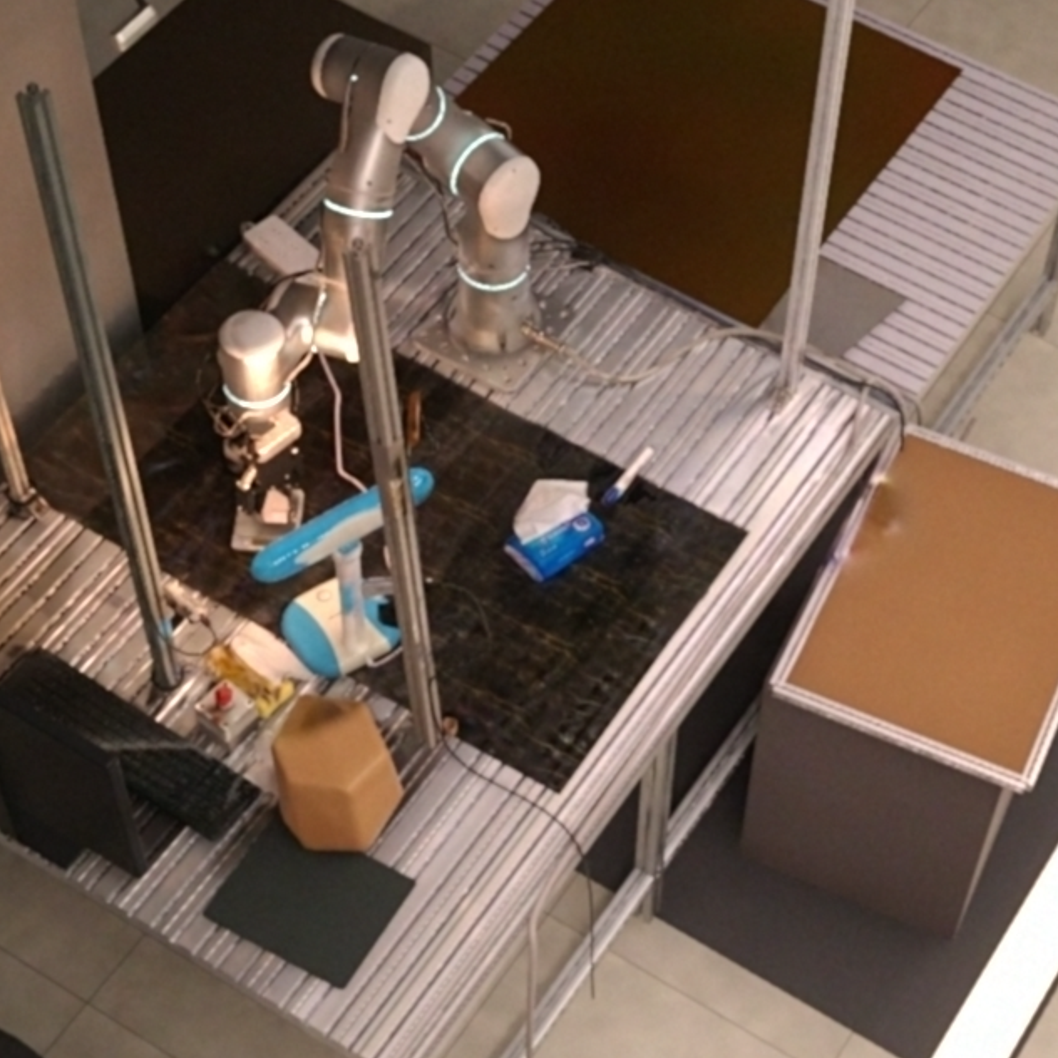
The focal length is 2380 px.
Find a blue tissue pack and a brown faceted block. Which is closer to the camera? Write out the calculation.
Blue tissue pack: pixel (548, 529), depth ≈ 399.5 cm
Brown faceted block: pixel (312, 775), depth ≈ 356.3 cm
Comparison: 356.3 < 399.5
Closer: brown faceted block
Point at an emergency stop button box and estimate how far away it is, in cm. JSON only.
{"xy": [233, 719], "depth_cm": 372.0}
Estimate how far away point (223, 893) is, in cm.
362.5
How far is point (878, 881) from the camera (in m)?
4.421
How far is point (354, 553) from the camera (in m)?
3.635
